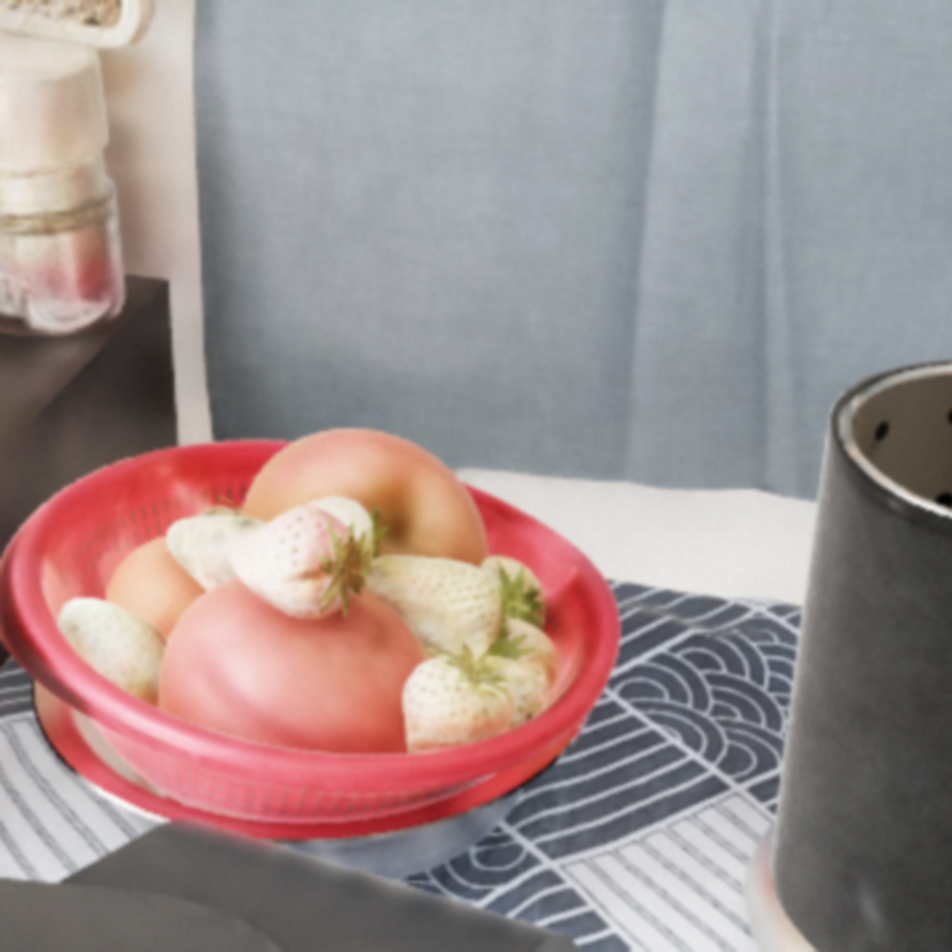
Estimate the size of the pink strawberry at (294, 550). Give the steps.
Real size ≈ 3.4 cm
Opposite edges: (259, 527), (359, 594)
Apparent size = √((359 - 259)² + (594 - 527)²) = 120 px
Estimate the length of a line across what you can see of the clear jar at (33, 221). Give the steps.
Real size ≈ 11.5 cm
Opposite edges: (10, 34), (48, 335)
Apparent size = √((48 - 10)² + (335 - 34)²) = 303 px
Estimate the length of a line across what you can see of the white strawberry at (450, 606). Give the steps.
Real size ≈ 3.4 cm
Opposite edges: (389, 606), (501, 606)
Apparent size = 501 - 389 = 112 px
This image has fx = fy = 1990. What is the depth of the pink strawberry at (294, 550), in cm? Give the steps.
Distance = focal length · real size / apparent size = 1990 · 3.4 / 120 = 56.4 cm
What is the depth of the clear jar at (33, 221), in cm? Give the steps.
Distance = focal length · real size / apparent size = 1990 · 11.5 / 303 = 75.5 cm
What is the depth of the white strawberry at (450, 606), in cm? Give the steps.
Distance = focal length · real size / apparent size = 1990 · 3.4 / 112 = 60.4 cm
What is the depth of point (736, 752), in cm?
67.5
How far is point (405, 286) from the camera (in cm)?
80.7
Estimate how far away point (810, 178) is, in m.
0.762
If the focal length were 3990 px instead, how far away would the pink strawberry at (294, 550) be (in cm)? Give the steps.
Distance = focal length · real size / apparent size = 3990 · 3.4 / 120 = 113.0 cm
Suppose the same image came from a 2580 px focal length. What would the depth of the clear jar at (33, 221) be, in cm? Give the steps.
Distance = focal length · real size / apparent size = 2580 · 11.5 / 303 = 97.9 cm
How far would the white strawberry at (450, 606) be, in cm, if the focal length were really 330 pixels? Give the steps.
Distance = focal length · real size / apparent size = 330 · 3.4 / 112 = 10.0 cm
